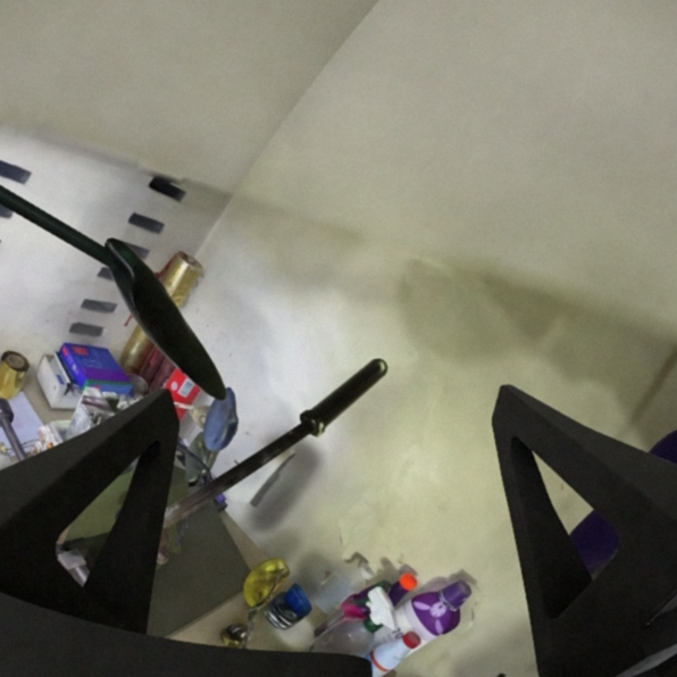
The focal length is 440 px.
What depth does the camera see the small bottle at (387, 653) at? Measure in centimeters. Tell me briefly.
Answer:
That's 60.8 centimetres.
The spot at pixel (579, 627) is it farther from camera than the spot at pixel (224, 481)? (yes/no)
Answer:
No.
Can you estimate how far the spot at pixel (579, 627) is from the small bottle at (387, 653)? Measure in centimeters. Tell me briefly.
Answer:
It comes to 72.1 centimetres.
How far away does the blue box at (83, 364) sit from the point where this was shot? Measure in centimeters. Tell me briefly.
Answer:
It's about 81.6 centimetres away.
